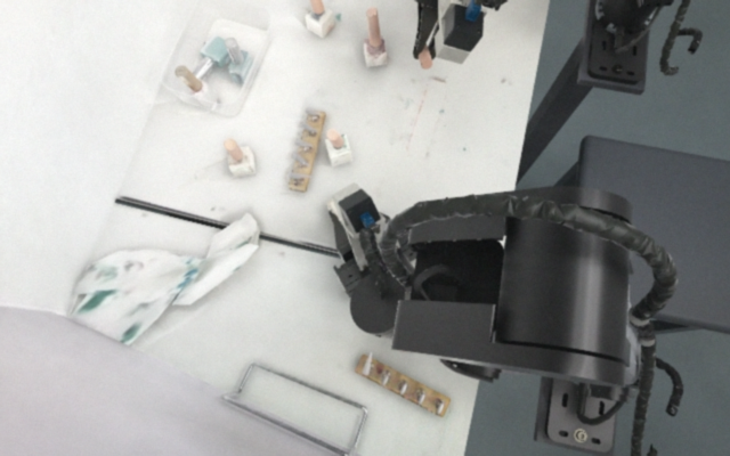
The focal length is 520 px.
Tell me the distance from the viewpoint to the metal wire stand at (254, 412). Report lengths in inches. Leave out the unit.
20.6
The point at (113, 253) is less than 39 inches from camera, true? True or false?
true
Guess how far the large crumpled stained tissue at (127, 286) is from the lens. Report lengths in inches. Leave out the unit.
24.7
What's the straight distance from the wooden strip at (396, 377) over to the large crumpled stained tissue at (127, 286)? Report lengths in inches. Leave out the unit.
13.4
